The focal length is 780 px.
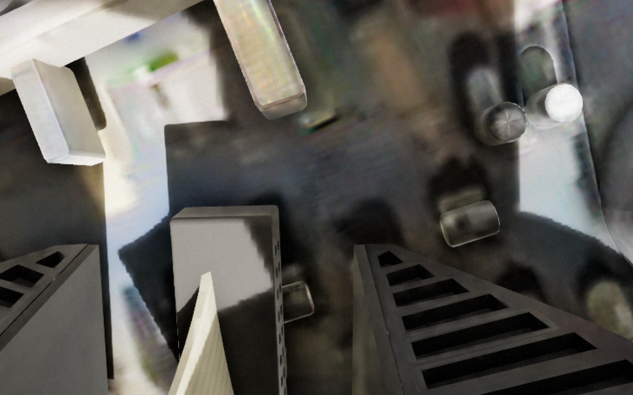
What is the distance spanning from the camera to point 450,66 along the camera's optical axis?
0.323 ft

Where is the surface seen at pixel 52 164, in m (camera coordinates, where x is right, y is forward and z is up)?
(-0.033, 0.099, 0.004)

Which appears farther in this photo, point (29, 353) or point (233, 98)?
point (233, 98)

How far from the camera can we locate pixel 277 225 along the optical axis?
0.287 feet

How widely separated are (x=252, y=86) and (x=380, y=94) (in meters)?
0.025

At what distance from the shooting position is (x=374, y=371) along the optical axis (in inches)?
2.37

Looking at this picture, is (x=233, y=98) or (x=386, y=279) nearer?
(x=386, y=279)

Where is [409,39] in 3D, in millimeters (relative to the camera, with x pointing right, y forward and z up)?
(12, 98, 20)

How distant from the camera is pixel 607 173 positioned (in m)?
0.097

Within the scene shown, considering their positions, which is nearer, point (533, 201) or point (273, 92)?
point (273, 92)

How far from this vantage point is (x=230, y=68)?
0.323 ft

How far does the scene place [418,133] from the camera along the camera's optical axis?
0.324 feet

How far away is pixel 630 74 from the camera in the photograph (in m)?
0.099

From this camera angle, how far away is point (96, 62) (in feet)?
0.323

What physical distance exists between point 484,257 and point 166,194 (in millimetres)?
41

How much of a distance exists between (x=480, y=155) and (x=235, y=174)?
0.031 m

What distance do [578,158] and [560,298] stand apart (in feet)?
0.059

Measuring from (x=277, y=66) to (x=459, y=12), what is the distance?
0.102 ft

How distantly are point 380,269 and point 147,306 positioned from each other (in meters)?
0.038

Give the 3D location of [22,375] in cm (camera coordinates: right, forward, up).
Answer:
(-2.3, 6.1, -1.4)

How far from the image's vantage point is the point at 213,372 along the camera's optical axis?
0.270 ft
